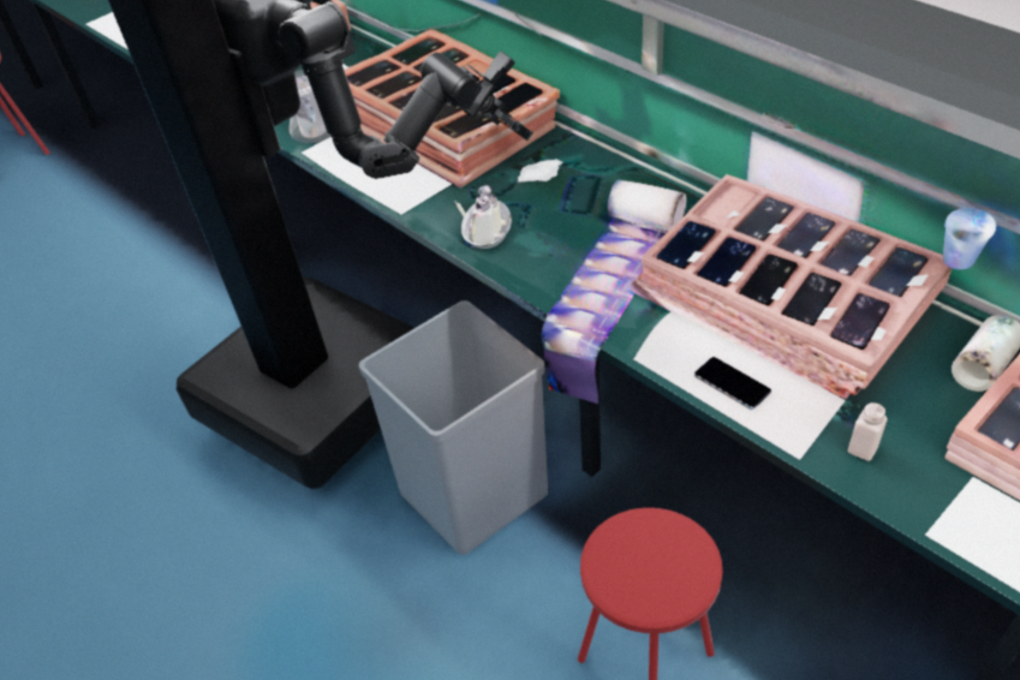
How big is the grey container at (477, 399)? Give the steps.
Physical size ≈ 62.8 cm
Edges: (413, 329), (523, 512)
Apparent size = √((523 − 413)² + (512 − 329)²) = 214 px
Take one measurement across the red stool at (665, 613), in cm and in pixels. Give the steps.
Physical size ≈ 28.4 cm
Edges: (591, 612), (707, 615)
Apparent size = √((707 − 591)² + (615 − 612)²) = 116 px
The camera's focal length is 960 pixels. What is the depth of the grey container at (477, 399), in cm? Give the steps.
Distance from the camera = focal length × physical size ÷ apparent size = 960 × 62.8 ÷ 214 = 281.7 cm
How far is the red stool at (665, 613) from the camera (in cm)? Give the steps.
Distance from the camera = focal length × physical size ÷ apparent size = 960 × 28.4 ÷ 116 = 235.0 cm
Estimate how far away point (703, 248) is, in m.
2.245
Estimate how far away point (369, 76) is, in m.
2.818
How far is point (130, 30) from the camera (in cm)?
206.4
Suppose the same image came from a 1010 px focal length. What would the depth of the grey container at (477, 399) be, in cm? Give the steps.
Distance from the camera = focal length × physical size ÷ apparent size = 1010 × 62.8 ÷ 214 = 296.4 cm
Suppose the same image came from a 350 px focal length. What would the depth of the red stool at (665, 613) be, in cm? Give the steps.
Distance from the camera = focal length × physical size ÷ apparent size = 350 × 28.4 ÷ 116 = 85.7 cm
